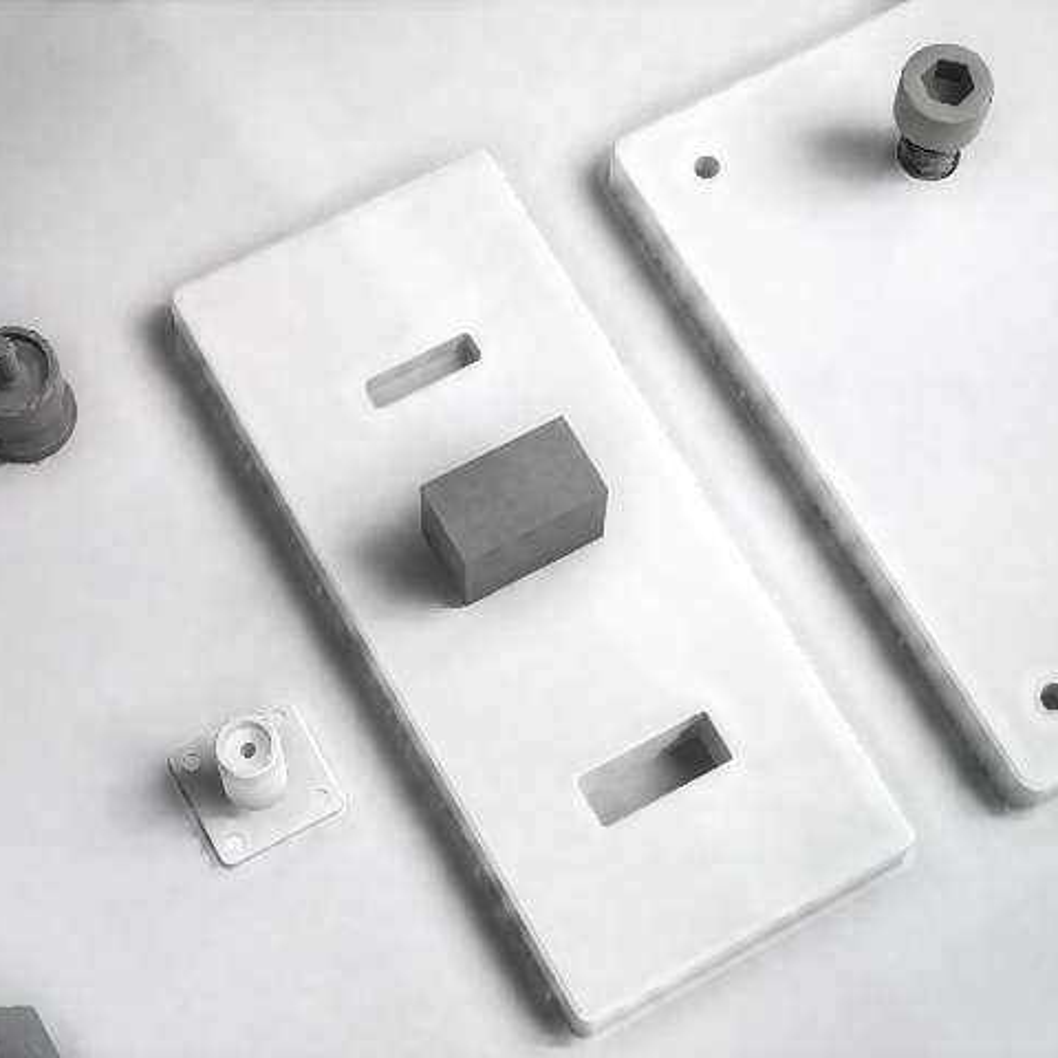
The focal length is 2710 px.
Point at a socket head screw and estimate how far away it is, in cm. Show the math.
Pixel: (940, 120)
Edges: (894, 97), (982, 127)
Apparent span = √((982 - 894)² + (127 - 97)²) = 93 px
Actual span ≈ 1.3 cm
Depth = focal length × actual span / apparent span = 2710 × 1.3 / 93 = 37.9 cm
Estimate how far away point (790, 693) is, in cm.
35.5
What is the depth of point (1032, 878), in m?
0.355
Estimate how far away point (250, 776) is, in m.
0.339
